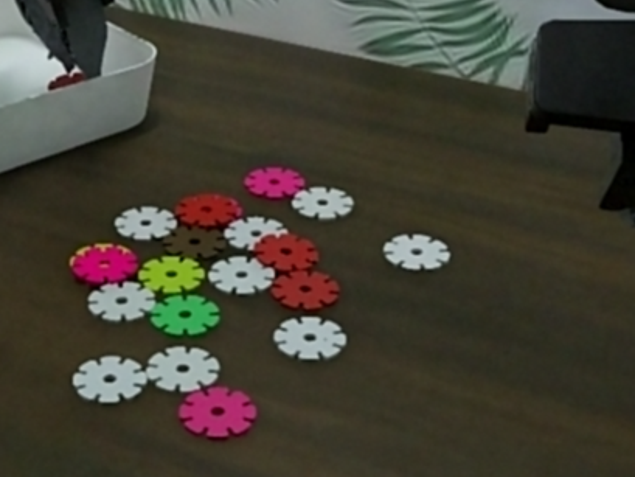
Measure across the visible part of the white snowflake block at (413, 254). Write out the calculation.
Actual size ≈ 3.2 cm
Edge pixels: (383, 254), (449, 254)
Size in the image = 449 - 383 = 66 px
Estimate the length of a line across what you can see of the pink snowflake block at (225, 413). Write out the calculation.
Actual size ≈ 3.2 cm
Edge pixels: (178, 413), (256, 413)
Size in the image = 256 - 178 = 78 px
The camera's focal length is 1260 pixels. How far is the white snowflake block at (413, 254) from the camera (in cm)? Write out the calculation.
Depth = focal length × actual size / size in the image = 1260 × 3.2 / 66 = 61.1 cm
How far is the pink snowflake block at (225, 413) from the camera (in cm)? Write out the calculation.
Depth = focal length × actual size / size in the image = 1260 × 3.2 / 78 = 51.7 cm
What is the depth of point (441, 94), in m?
0.78
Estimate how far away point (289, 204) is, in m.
0.67
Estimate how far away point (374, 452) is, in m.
0.51
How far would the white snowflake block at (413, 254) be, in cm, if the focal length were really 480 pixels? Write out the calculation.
Depth = focal length × actual size / size in the image = 480 × 3.2 / 66 = 23.3 cm
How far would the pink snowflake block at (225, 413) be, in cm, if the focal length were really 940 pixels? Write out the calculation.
Depth = focal length × actual size / size in the image = 940 × 3.2 / 78 = 38.6 cm
